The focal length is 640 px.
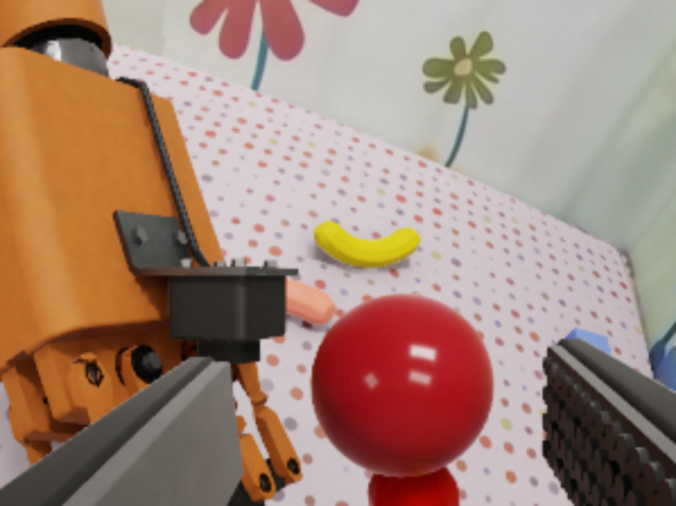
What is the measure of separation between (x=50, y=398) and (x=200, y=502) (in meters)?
0.076

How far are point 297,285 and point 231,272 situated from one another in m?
0.201

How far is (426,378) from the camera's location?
103mm

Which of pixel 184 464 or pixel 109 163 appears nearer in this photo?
pixel 184 464

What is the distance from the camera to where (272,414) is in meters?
0.201

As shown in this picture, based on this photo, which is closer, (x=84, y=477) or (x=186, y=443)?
(x=84, y=477)

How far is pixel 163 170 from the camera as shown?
19.8 centimetres

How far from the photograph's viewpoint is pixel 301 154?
49.8cm

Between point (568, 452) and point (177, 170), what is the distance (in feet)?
0.521

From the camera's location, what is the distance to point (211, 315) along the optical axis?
0.153 meters

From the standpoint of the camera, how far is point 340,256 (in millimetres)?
398

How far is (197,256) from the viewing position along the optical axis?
7.27 inches

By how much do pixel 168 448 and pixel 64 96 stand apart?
0.129 meters

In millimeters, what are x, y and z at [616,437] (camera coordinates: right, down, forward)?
(30, 20, 64)

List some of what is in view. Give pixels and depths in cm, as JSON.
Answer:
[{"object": "yellow curved stick", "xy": [387, 256], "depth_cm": 41.0}]

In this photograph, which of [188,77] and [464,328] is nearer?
[464,328]

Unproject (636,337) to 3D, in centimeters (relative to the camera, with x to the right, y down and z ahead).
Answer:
(24.0, 6.5, 47.5)

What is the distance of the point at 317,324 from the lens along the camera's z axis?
1.154ft
